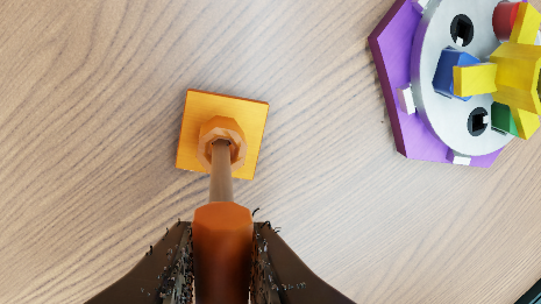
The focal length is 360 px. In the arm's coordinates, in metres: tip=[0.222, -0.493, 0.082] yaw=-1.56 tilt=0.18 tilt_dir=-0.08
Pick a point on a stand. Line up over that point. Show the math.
Stand: at (221, 110)
Spot straight below the gripper: (219, 128)
Offset right in the image ≈ 0.001 m
Offset up in the image ≈ 0.011 m
Image right, in the arm's axes = (cos(yaw), sin(yaw)) = (cos(-1.56), sin(-1.56)) = (0.011, -1.000)
Image up, in the arm's axes = (-sin(yaw), cos(yaw)) = (1.000, 0.011)
Move = offset right × image right + offset up × image up = 0.001 × (0.011, -1.000) + 0.011 × (1.000, 0.011) = (0.011, -0.001) m
Target = tip + move = (0.222, -0.493) + (0.011, -0.001) = (0.233, -0.494) m
Distance to move = √(0.011² + (-0.001)²) = 0.011 m
Already lined up (within 0.02 m)? 0.011 < 0.02, so yes
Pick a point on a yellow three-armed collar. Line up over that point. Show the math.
Yellow three-armed collar: at (519, 61)
Spot straight below the gripper: (219, 128)
Offset right in the image ≈ 0.154 m
Offset up in the image ≈ 0.053 m
Image right, in the arm's axes = (cos(yaw), sin(yaw)) = (cos(-1.56), sin(-1.56)) = (0.011, -1.000)
Image up, in the arm's axes = (-sin(yaw), cos(yaw)) = (1.000, 0.011)
Move = offset right × image right + offset up × image up = 0.154 × (0.011, -1.000) + 0.053 × (1.000, 0.011) = (0.055, -0.153) m
Target = tip + move = (0.222, -0.493) + (0.055, -0.153) = (0.277, -0.646) m
Distance to move = √(0.055² + (-0.153)²) = 0.163 m
Already lined up (within 0.02 m)? 0.163 ≥ 0.02, so no
